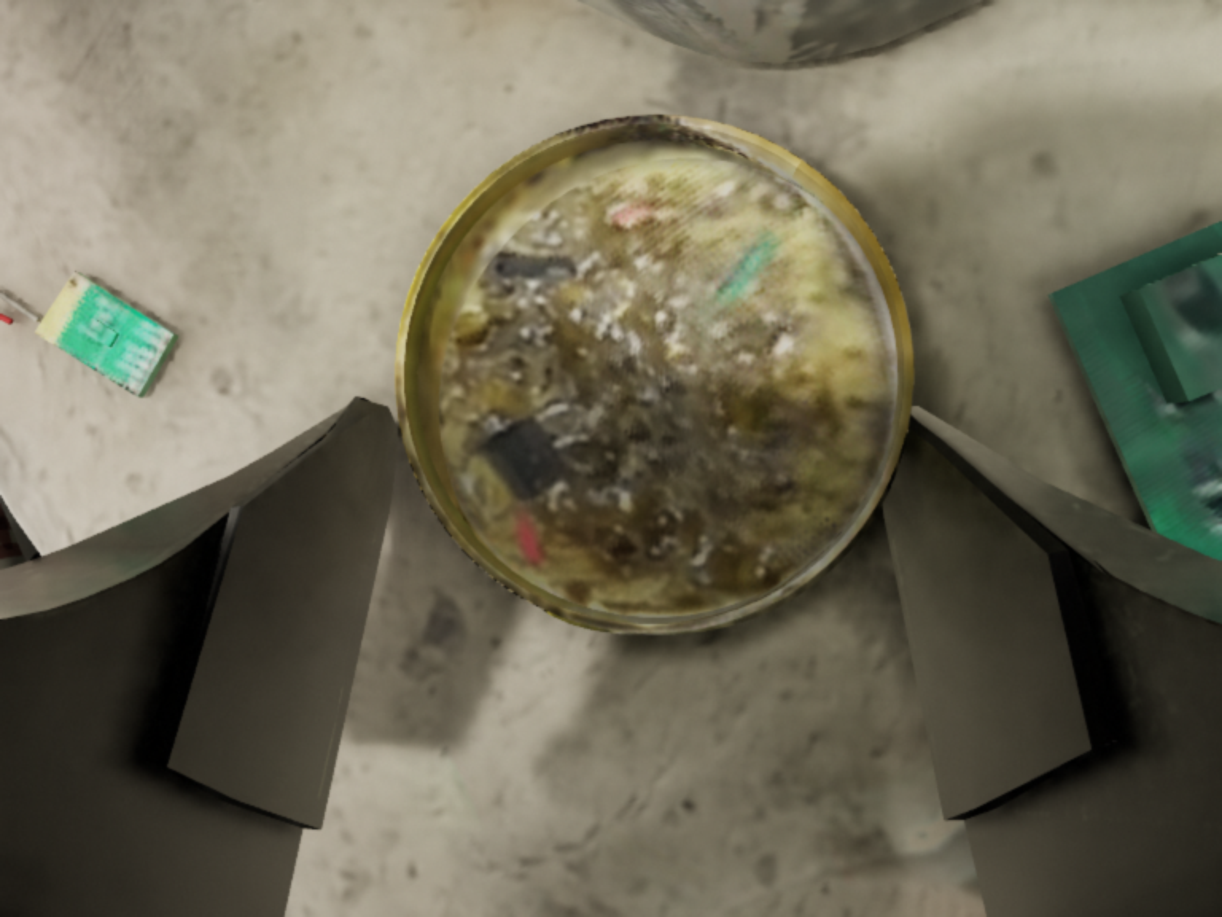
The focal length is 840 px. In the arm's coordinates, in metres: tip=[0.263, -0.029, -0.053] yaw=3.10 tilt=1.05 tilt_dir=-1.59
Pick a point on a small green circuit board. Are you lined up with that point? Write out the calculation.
Small green circuit board: pixel (126, 351)
Where the gripper would land, going straight down: (634, 403)
Offset right in the picture ≈ -0.096 m
Offset up in the picture ≈ 0.010 m
Picture right, in the arm's axes = (cos(yaw), sin(yaw)) = (cos(3.10), sin(3.10)) = (-0.999, 0.042)
Picture up, in the arm's axes = (-sin(yaw), cos(yaw)) = (-0.042, -0.999)
Move = offset right × picture right + offset up × picture up = -0.096 × (-0.999, 0.042) + 0.010 × (-0.042, -0.999) = (0.095, -0.014) m
Target = tip + move = (0.263, -0.029) + (0.095, -0.014) = (0.358, -0.043) m
Distance to move = √(0.095² + (-0.014)²) = 0.096 m
Lined up (within 0.02 m)? 0.096 ≥ 0.02, so no
